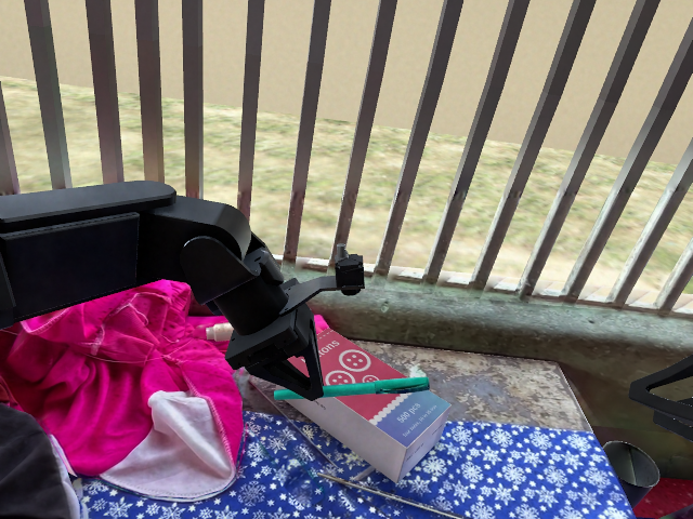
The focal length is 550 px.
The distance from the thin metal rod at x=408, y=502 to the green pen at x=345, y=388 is 13.9 centimetres.
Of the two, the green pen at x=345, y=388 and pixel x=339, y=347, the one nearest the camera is the green pen at x=345, y=388.
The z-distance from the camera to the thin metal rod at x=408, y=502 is 55.8 centimetres.
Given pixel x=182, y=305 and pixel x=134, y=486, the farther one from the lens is pixel x=182, y=305.
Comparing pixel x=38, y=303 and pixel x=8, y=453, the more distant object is pixel x=8, y=453.
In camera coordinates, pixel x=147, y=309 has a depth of 65.8 centimetres.
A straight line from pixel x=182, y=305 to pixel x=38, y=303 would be 32.8 centimetres long.
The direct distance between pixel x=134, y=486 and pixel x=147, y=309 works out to 20.6 centimetres.
